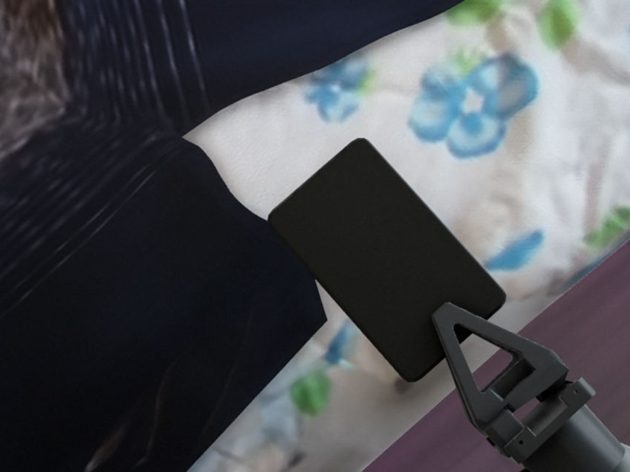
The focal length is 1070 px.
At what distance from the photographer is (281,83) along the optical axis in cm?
79.9

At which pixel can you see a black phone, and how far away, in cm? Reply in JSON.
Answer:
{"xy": [396, 296], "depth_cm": 70.4}

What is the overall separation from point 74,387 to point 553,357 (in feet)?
1.12

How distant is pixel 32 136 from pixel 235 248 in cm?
17.6

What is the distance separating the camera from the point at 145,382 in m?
0.77

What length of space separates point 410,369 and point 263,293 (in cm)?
13.1

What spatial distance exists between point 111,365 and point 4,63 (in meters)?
0.24

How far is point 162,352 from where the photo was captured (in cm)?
77.4

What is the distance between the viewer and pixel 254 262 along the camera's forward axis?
2.534 ft

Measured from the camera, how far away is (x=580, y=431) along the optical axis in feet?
2.19

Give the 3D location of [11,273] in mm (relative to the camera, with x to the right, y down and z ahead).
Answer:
(-222, 28, 788)

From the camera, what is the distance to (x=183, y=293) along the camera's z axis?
778 millimetres

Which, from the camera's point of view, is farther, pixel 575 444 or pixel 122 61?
pixel 122 61

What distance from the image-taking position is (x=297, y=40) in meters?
0.80

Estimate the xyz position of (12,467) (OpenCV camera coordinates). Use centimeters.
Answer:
(-21.6, 16.6, 76.9)

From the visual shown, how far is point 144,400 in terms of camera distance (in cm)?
77.0

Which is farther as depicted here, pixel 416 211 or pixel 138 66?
pixel 138 66
